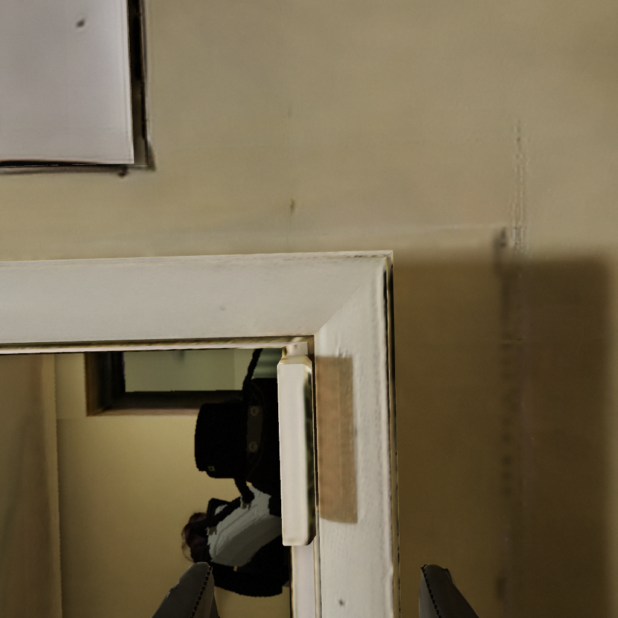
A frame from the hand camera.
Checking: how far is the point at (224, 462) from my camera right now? 15.2 cm
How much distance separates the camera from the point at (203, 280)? 14.1 cm
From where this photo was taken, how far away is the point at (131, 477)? 15.3 cm
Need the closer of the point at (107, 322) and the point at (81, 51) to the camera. the point at (107, 322)
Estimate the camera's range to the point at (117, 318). 14.3 cm
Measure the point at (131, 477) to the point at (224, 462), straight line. 3.3 cm
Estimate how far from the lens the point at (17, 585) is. 15.4 cm
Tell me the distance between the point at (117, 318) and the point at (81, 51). 18.9 cm
